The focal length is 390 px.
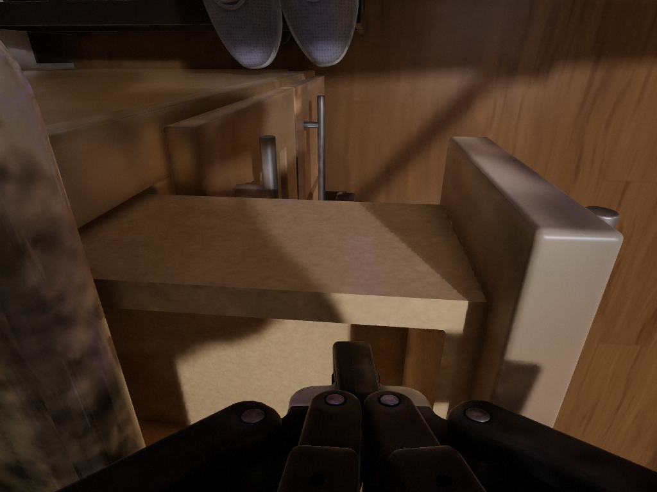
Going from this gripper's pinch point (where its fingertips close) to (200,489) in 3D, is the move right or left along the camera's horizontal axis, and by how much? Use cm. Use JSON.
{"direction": "left", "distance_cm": 3.4}

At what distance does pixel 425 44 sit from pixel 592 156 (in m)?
0.449

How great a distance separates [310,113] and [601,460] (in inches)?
22.66

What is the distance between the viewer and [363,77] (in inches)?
33.01

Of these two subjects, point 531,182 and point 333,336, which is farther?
point 333,336

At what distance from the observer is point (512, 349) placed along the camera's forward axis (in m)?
0.098

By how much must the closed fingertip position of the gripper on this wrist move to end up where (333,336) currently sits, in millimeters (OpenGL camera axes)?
(-5, -9, -85)

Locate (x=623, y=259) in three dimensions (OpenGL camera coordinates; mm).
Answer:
(733, -34, -959)

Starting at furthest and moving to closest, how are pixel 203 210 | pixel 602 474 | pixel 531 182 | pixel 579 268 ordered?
pixel 203 210 → pixel 531 182 → pixel 579 268 → pixel 602 474

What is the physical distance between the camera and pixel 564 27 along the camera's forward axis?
76.0 cm

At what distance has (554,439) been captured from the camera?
0.074 meters

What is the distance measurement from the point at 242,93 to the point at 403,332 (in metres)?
0.247

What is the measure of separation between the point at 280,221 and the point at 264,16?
43.1 centimetres

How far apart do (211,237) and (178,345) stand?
0.377 ft

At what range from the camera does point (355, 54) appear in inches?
32.32

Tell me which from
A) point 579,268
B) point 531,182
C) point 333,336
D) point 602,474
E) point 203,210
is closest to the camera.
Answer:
point 602,474

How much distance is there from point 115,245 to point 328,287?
0.086 m

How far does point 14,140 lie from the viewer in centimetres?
7.0

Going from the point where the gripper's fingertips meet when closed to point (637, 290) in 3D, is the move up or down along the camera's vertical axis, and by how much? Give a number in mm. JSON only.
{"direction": "down", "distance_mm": 72}

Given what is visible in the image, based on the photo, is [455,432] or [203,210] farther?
[203,210]

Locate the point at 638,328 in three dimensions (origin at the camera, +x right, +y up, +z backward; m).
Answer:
(0.836, -0.222, -1.040)

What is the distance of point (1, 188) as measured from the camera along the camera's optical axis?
69 millimetres

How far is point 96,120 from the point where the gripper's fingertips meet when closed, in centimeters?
14.9

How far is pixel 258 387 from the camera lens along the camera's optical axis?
244mm

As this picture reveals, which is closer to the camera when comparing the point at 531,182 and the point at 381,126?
the point at 531,182

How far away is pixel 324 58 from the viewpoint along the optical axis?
50.5 cm

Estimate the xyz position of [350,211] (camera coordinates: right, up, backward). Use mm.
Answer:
(10, 16, -177)
